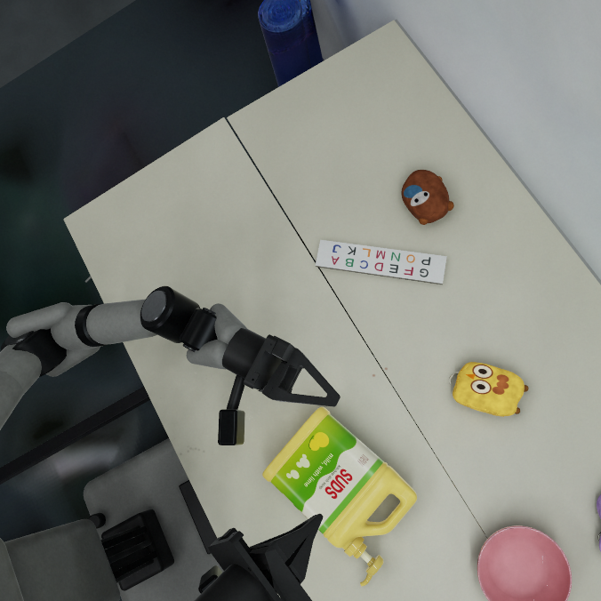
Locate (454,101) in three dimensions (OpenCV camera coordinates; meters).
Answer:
(0.293, -0.377, 1.067)

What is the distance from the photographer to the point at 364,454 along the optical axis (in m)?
0.892

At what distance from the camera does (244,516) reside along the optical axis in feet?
3.178

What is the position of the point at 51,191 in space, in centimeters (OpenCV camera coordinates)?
(-91.9, -40.1, 206.9)

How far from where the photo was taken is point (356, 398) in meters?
0.979

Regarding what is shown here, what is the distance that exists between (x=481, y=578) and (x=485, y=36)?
827mm

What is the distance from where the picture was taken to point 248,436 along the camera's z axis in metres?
0.997

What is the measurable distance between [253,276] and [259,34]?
4.477ft

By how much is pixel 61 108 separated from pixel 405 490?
195.3cm

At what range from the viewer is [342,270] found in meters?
1.033

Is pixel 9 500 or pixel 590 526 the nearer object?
pixel 590 526

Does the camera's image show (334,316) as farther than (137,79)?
No

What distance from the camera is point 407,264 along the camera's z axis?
3.316 feet

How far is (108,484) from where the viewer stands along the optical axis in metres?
1.598

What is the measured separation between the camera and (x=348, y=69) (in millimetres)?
1120

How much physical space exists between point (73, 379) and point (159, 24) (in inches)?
53.63

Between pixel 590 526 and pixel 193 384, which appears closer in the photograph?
pixel 590 526
